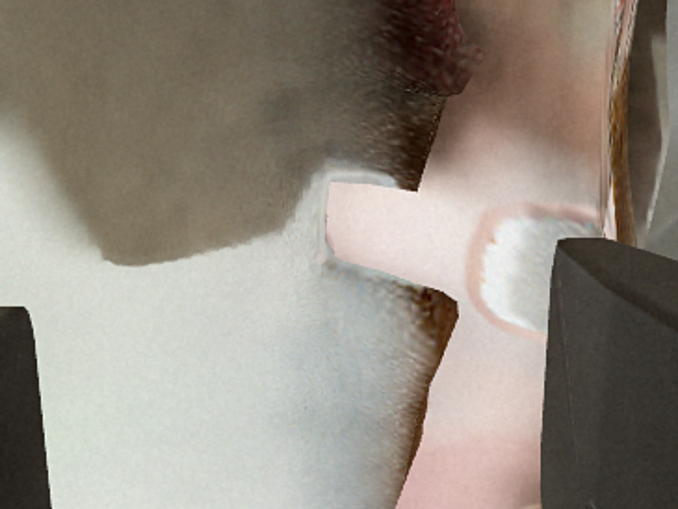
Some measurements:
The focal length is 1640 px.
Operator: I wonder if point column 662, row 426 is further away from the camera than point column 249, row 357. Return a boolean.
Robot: False
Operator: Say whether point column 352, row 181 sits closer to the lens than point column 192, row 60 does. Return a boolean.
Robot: False
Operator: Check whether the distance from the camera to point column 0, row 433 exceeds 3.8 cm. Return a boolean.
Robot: True
